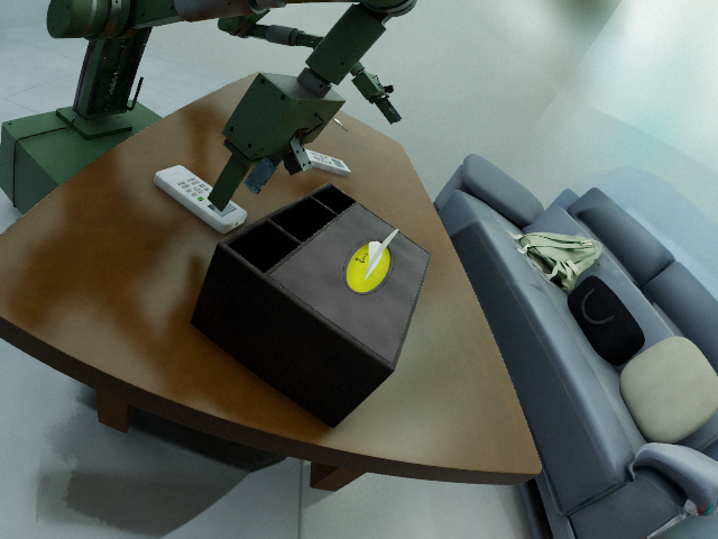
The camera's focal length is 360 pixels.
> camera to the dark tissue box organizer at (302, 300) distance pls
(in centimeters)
~26.1 cm
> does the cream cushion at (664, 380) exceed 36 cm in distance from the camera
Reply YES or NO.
YES
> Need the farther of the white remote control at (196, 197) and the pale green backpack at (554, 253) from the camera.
the pale green backpack
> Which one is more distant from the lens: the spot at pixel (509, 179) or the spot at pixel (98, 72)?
the spot at pixel (509, 179)
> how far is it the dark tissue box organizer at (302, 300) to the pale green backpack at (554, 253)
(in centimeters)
~150.5 cm
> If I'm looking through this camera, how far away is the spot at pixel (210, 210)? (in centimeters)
~42.0 cm
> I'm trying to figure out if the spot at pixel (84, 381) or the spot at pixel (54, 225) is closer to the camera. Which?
the spot at pixel (84, 381)
